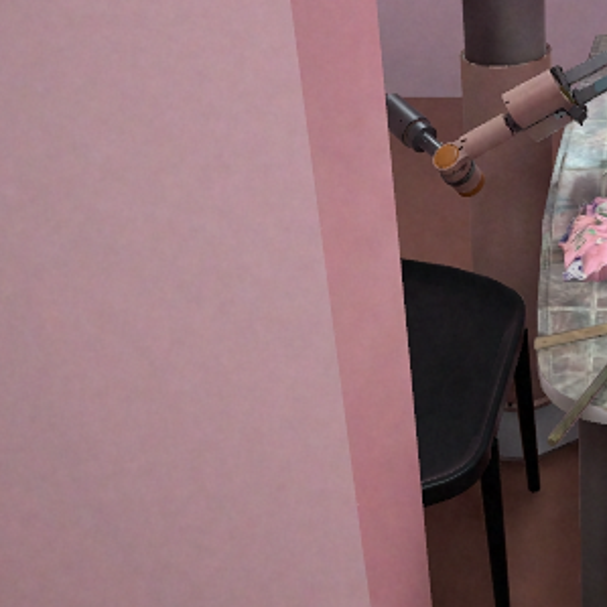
Find the distance between the surface at 577,277 and the camera. In metres, please. Format: JSON
=> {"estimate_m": 1.69}
How much extra distance from the camera does the surface at 530,315 have compared with the pink patterned cloth at 601,230? In metres, please. Format: JSON
=> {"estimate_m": 0.76}
How far is the surface at 482,214 from where the picture was taken? In metres, please. Format: JSON
=> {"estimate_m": 2.43}
Distance from the pink patterned cloth at 601,230 to the surface at 482,214? In metres, please. Format: JSON
=> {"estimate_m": 0.68}
Estimate the depth separation of the surface at 506,84 relative to the surface at 597,478. In metres, please. Format: JSON
=> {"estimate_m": 0.58}
How far from the camera would you say the black stool at 463,366 is? In metres, please. Format: JSON
=> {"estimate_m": 2.15}
Depth reading at the surface at 508,319? In metres, please. Format: JSON
=> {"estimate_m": 2.26}
Please tell me the depth of the surface at 419,409 as seen from the camera. In metres, please. Format: JSON
=> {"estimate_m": 2.05}
